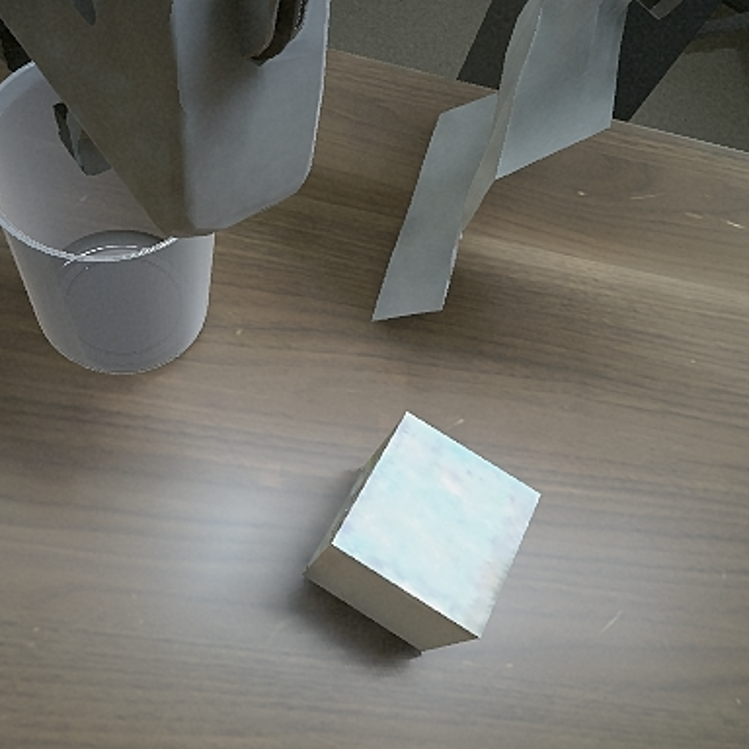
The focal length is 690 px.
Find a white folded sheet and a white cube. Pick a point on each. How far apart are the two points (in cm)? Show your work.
White folded sheet: pixel (566, 67), depth: about 21.6 cm
White cube: pixel (404, 551), depth: about 21.1 cm
Difference in the image plane: about 15.8 cm
Depth difference = 21.6 - 21.1 = 0.5 cm
Total distance = sqrt(difference in the image plane^2 + depth difference^2) = sqrt(15.8^2 + 0.5^2) = 15.8 cm
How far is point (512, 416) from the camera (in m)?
0.30
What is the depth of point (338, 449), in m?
0.28
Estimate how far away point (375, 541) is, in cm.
21.1
